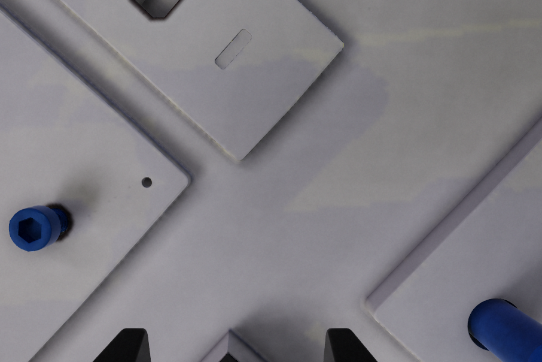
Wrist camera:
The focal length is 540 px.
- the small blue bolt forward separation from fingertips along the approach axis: 6.2 cm
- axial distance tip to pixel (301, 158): 9.3 cm
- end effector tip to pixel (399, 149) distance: 10.8 cm
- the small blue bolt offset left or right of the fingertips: 6.3 cm to the left
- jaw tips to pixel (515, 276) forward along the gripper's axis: 6.6 cm
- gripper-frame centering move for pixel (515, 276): 8.7 cm to the right; 3.5 cm down
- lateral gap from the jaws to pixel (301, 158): 2.0 cm to the right
